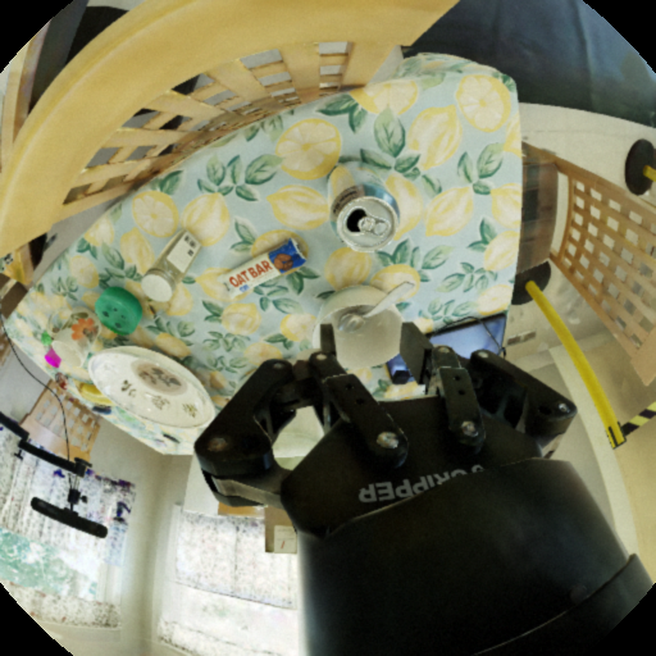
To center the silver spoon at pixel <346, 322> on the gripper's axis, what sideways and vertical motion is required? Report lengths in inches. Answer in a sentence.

The in-plane displacement from the gripper axis to the silver spoon at pixel <346, 322> amounts to 1.0 in to the right and 4.3 in down.

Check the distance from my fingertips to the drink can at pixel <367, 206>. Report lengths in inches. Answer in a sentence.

Distance from the claw tips to the drink can at pixel <367, 206> is estimated at 4.8 in.

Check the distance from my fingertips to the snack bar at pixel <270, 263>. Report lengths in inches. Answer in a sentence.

Distance from the claw tips to the snack bar at pixel <270, 263> is estimated at 10.0 in.

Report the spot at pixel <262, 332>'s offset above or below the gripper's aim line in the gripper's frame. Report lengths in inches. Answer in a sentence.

The TCP, moving up or down in the gripper frame to center on the spot at pixel <262, 332>, needs to go 5.4 in down.

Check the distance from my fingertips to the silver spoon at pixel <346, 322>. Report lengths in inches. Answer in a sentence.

Distance from the claw tips to the silver spoon at pixel <346, 322> is estimated at 12.1 in.

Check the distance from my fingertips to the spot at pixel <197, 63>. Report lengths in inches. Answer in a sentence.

Distance from the claw tips to the spot at pixel <197, 63> is estimated at 8.9 in.

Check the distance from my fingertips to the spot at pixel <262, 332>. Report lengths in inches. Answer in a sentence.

Distance from the claw tips to the spot at pixel <262, 332> is estimated at 14.3 in.

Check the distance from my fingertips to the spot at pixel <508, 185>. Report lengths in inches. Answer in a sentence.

Distance from the claw tips to the spot at pixel <508, 185> is estimated at 12.9 in.

